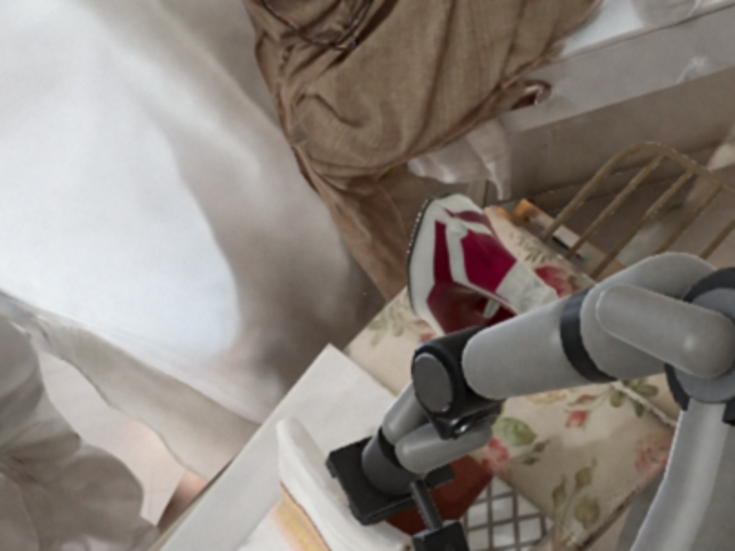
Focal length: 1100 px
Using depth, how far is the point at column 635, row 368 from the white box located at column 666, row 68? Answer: 2.8 feet
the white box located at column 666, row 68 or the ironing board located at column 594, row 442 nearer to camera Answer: the ironing board
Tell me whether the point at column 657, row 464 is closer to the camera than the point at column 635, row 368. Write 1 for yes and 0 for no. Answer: 0
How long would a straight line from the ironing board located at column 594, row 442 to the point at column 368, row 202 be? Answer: 2.3 feet
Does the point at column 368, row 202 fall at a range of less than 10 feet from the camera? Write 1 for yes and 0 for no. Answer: 1
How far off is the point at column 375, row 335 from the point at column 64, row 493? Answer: 1.4 feet
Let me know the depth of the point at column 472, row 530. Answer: 3.5 feet
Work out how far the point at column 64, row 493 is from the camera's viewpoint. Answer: 4.3 feet
